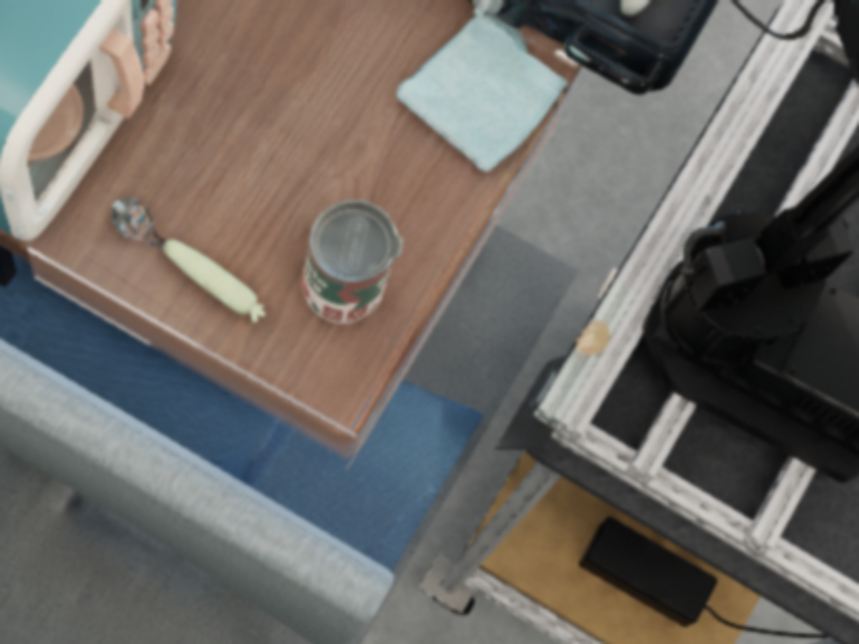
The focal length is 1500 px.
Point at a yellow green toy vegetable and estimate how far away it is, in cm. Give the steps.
Pixel: (197, 268)
Edge pixels: (114, 205), (258, 318)
Size in pixels = sqrt((258 - 114)^2 + (318 - 205)^2) = 183 px
Real size: about 14.8 cm
Distance = focal length * real size / size in pixels = 1500 * 14.8 / 183 = 121.3 cm
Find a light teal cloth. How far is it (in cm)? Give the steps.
Pixel: (469, 101)
Edge pixels: (441, 48), (526, 136)
Size in pixels = sqrt((526 - 441)^2 + (136 - 48)^2) = 122 px
Real size: about 10.4 cm
Distance = focal length * real size / size in pixels = 1500 * 10.4 / 122 = 127.9 cm
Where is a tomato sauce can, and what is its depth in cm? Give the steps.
Pixel: (347, 235)
Edge pixels: (323, 317), (371, 203)
Size in pixels = sqrt((371 - 323)^2 + (317 - 203)^2) = 124 px
Real size: about 9.9 cm
Distance = focal length * real size / size in pixels = 1500 * 9.9 / 124 = 119.8 cm
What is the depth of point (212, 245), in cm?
119.9
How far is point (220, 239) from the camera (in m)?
1.201
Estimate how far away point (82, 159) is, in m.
1.189
